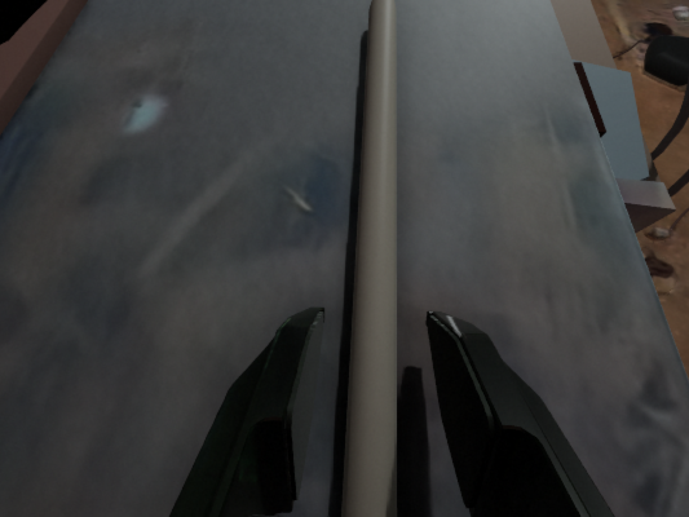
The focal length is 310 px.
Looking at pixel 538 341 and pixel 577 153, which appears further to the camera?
pixel 577 153

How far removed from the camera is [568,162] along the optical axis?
14.5cm

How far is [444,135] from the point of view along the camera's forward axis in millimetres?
154

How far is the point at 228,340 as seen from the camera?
4.67 inches

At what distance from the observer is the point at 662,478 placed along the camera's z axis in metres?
0.10

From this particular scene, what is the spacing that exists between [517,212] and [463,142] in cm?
4.4

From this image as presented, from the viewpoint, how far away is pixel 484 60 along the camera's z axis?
17.4 cm

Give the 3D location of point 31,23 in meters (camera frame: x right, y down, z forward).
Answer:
(-0.182, -0.137, 0.186)

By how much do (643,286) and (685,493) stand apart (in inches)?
2.70

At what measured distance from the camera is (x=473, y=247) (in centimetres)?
12.9

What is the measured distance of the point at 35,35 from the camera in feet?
0.60

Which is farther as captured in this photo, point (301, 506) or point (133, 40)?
point (133, 40)

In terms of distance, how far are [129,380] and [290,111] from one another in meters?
0.14

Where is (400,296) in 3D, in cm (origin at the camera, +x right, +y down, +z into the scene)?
(2.2, 1.5, 12.2)

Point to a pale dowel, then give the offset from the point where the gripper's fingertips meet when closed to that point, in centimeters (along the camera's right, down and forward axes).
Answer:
[380,129], offset (0.5, -7.7, 2.8)

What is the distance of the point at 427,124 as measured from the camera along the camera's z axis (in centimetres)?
15.7

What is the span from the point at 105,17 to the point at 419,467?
0.30m

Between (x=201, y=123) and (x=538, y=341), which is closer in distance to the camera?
(x=538, y=341)
